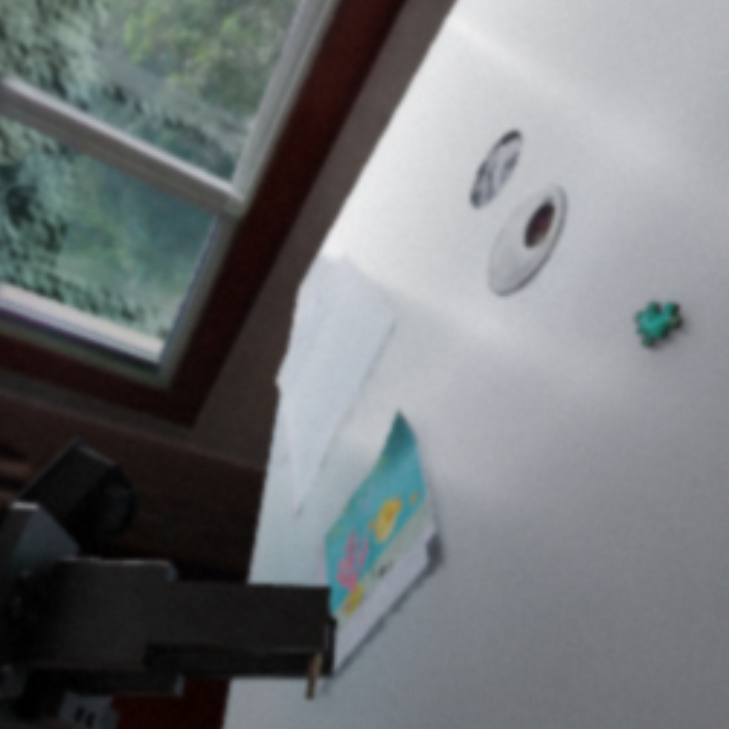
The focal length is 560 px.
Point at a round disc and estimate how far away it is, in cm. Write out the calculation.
Pixel: (524, 257)
Edge pixels: (498, 296), (554, 184)
Size in the image = √((554 - 498)² + (296 - 184)²) = 125 px
Physical size ≈ 6.7 cm
Distance = focal length · physical size / size in the image = 560 · 6.7 / 125 = 30.0 cm
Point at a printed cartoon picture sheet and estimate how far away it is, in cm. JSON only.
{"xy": [370, 582], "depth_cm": 33.2}
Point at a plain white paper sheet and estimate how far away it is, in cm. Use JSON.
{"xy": [318, 393], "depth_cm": 59.3}
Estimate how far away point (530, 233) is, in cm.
33.5
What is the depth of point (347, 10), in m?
1.260
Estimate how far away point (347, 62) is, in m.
1.327
